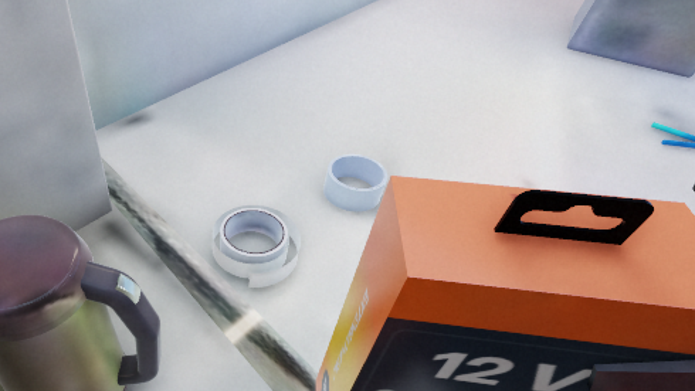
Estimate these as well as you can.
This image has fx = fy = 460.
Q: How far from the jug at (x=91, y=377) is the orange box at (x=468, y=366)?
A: Roughly 35.0 cm.
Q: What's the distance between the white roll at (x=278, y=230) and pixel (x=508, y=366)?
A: Roughly 49.2 cm.
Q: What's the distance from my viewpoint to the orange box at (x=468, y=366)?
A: Roughly 20.1 cm.
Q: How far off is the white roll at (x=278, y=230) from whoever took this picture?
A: Roughly 66.4 cm.
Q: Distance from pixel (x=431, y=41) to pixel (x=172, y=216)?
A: Roughly 86.2 cm.
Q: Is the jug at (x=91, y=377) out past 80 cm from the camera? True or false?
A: False.
